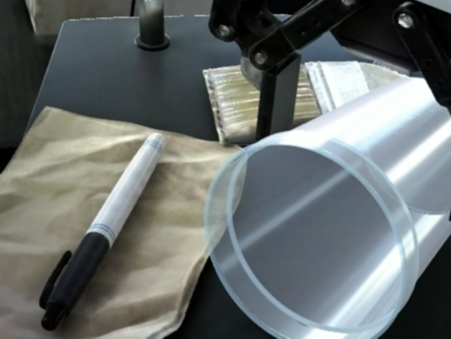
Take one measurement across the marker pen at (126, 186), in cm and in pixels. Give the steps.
True span ≈ 1.1 cm
Opposite edges: (118, 181), (140, 194)
Span in the image = √((140 − 118)² + (194 − 181)²) = 26 px
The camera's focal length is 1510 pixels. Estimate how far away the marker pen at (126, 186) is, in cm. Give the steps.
Distance from the camera = focal length × true span ÷ span in the image = 1510 × 1.1 ÷ 26 = 63.9 cm
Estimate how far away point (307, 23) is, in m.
0.59
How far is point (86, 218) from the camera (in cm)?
66.4
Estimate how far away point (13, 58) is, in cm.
208.0
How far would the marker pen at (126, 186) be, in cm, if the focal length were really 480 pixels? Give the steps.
Distance from the camera = focal length × true span ÷ span in the image = 480 × 1.1 ÷ 26 = 20.3 cm
